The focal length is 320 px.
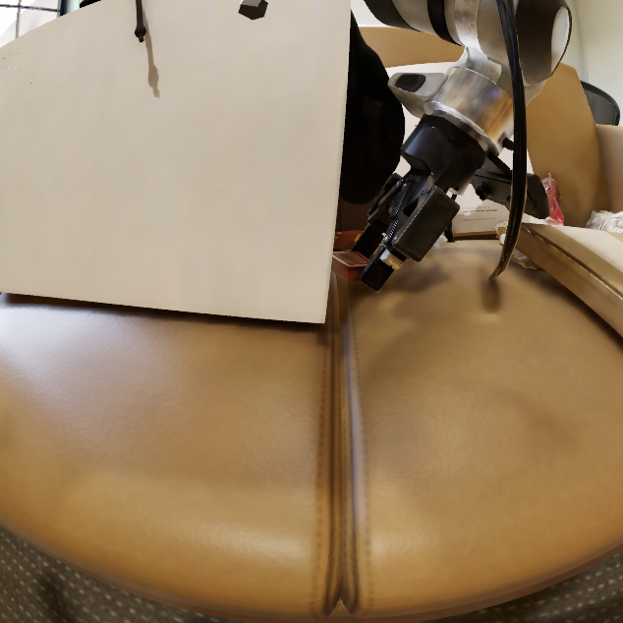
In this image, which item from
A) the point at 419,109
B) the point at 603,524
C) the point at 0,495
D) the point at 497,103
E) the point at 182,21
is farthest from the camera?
the point at 419,109

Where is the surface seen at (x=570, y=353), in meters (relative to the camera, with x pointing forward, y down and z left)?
(0.162, 0.027, -0.169)

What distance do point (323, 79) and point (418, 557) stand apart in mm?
256

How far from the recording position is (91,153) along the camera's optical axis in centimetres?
17.8

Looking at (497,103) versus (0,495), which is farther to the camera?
(497,103)

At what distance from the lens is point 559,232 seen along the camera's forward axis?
0.777 ft

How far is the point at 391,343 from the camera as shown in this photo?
21.4 cm

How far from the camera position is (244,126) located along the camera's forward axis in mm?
177

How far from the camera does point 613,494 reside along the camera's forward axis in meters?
0.090

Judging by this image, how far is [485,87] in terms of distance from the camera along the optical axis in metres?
0.198

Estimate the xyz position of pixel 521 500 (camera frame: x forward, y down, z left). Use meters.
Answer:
(0.103, 0.083, -0.092)

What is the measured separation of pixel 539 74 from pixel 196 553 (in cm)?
37.3

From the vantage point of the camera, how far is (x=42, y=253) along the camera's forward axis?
20.4 centimetres

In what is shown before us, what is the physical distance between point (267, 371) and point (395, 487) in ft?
0.337

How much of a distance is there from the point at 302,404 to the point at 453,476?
88 millimetres

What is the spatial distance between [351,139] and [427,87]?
0.116 meters

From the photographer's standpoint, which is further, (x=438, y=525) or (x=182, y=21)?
(x=182, y=21)

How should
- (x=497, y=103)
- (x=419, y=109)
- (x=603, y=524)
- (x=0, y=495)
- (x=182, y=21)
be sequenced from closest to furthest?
(x=603, y=524), (x=0, y=495), (x=182, y=21), (x=497, y=103), (x=419, y=109)

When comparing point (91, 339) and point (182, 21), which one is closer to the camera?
point (182, 21)

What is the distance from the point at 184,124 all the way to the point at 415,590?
0.917ft

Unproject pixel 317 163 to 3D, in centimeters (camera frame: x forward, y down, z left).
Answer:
(18.6, -9.2, -0.4)

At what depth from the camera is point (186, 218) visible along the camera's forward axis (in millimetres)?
198

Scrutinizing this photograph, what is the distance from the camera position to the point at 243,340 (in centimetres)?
21.8
